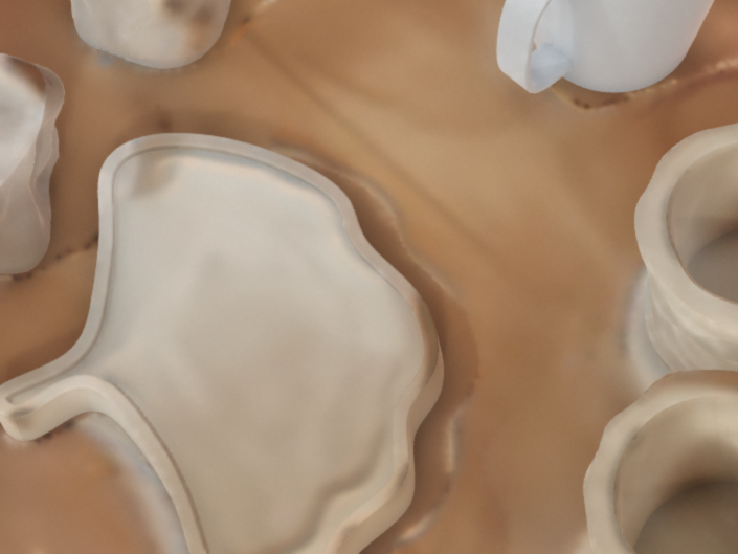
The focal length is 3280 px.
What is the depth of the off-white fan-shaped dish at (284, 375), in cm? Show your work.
Actual span ≈ 12.1 cm
Edge pixels: (93, 287), (414, 436)
Apparent span = √((414 - 93)² + (436 - 287)²) = 354 px
Distance from the camera = focal length · actual span / apparent span = 3280 · 12.1 / 354 = 112.1 cm
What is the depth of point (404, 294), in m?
1.08
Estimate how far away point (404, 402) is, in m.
1.06
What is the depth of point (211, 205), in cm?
110.8
